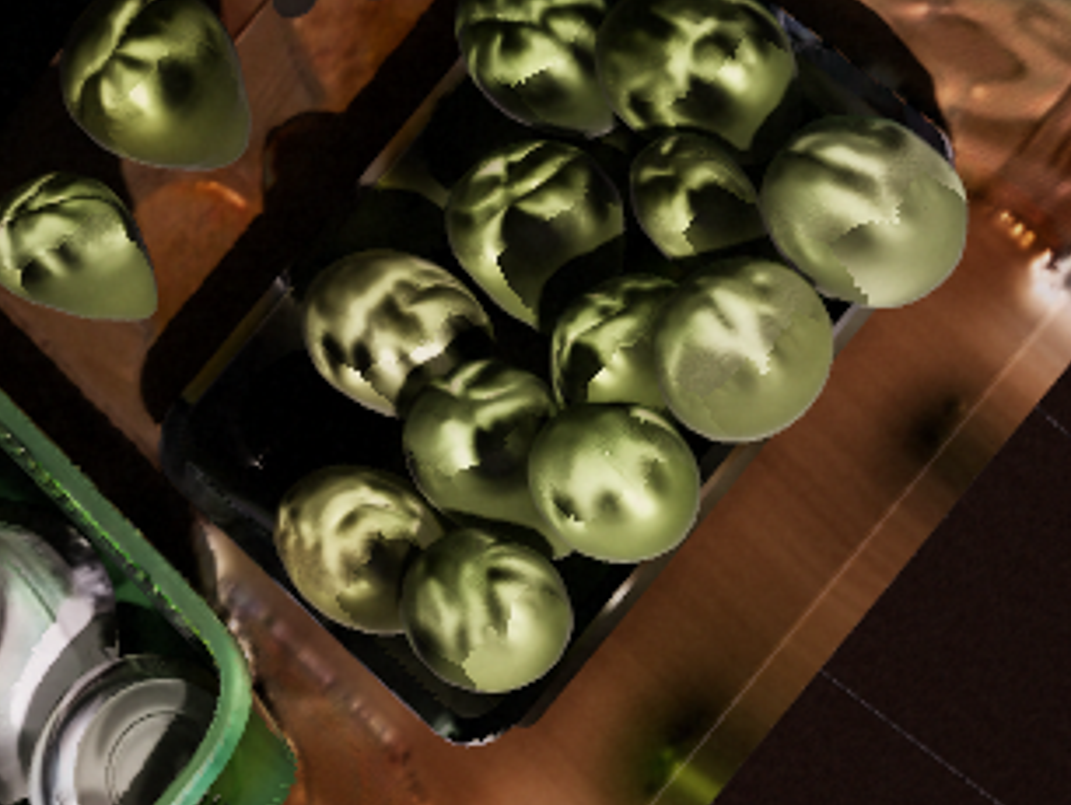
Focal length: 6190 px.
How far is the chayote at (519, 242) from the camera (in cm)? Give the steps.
Real size ≈ 7.3 cm
Endpoints: (476, 282), (601, 170)
Size in pixels = √((601 − 476)² + (282 − 170)²) = 168 px
Distance = focal length × real size / size in pixels = 6190 × 7.3 / 168 = 269.0 cm
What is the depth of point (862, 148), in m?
2.577
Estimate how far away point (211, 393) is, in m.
2.763
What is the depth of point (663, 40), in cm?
263.8
